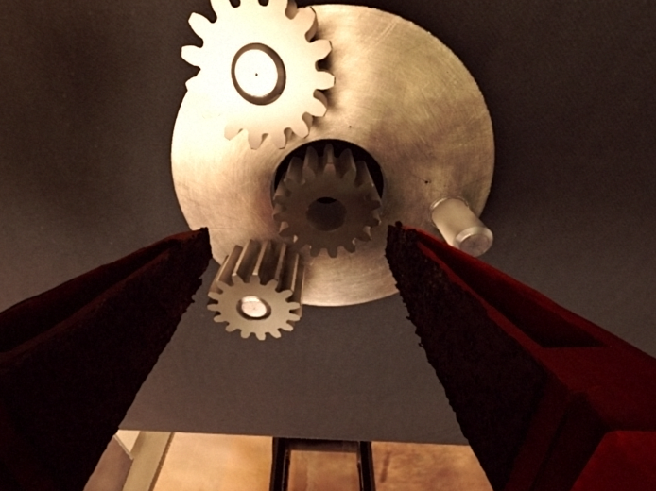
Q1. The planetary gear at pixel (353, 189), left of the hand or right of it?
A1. Relative to the end effector, the planetary gear at pixel (353, 189) falls on the right.

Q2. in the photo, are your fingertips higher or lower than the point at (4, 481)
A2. In the photo, the fingertips appear higher than the point at (4, 481).

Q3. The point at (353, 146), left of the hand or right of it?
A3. Relative to the end effector, the point at (353, 146) falls on the right.

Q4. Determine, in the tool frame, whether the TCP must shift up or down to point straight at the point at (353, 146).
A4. To aim directly at the point at (353, 146), the end effector must shift, in its own frame, up.

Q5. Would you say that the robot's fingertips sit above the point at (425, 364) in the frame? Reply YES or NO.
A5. YES.

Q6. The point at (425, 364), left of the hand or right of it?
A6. Relative to the end effector, the point at (425, 364) falls on the right.

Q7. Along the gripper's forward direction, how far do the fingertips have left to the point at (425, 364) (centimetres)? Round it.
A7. Depth-wise, along the approach, the point at (425, 364) lies in front of the fingers by 6 centimetres.

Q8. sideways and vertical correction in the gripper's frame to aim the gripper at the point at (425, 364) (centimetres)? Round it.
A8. The sideways and vertical offset from the gripper's axis to the point at (425, 364) is 8 centimetres to the right and 12 centimetres down.

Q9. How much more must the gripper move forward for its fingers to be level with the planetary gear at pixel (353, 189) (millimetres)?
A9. In the pointing direction, the distance still to close between the jaws and the planetary gear at pixel (353, 189) is 17 millimetres.

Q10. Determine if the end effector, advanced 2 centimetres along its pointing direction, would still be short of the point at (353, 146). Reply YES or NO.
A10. YES

